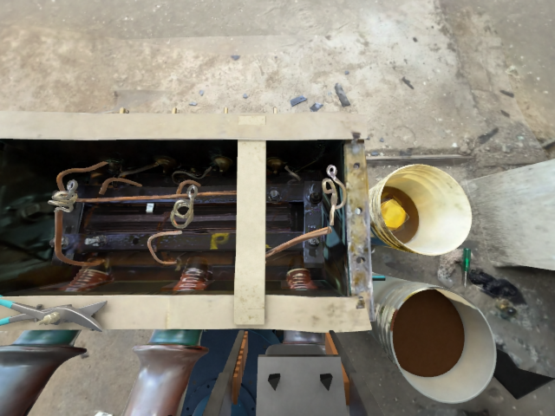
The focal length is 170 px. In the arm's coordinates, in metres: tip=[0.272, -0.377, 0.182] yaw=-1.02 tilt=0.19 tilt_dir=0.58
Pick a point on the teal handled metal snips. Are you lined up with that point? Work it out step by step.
Teal handled metal snips: pixel (53, 313)
Where the gripper would land: (281, 273)
Gap right in the image ≈ -0.322 m
Gap up in the image ≈ -0.025 m
Image right, in the arm's axes = (cos(yaw), sin(yaw)) = (cos(-1.02), sin(-1.02)) = (0.523, -0.852)
Image up, in the arm's axes = (-sin(yaw), cos(yaw)) = (0.852, 0.523)
Move = gap right · image right + gap up · image up = -0.322 · (0.523, -0.852) + (-0.025) · (0.852, 0.523) = (-0.190, 0.261) m
Goal = tip + move = (0.272, -0.377) + (-0.190, 0.261) = (0.082, -0.116) m
Length of the move = √((-0.190)² + 0.261²) = 0.323 m
Lined up (within 0.02 m)? 0.323 ≥ 0.02, so no
